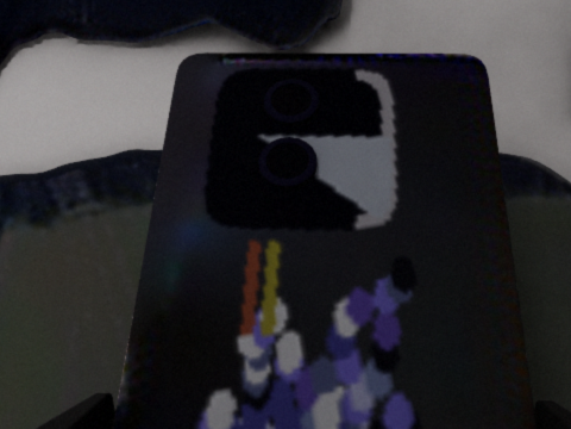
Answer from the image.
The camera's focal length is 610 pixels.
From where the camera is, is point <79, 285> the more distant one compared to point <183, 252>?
Yep
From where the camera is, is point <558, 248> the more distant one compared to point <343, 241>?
Yep
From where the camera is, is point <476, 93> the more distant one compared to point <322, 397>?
Yep
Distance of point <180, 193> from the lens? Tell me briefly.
Roughly 135 millimeters.
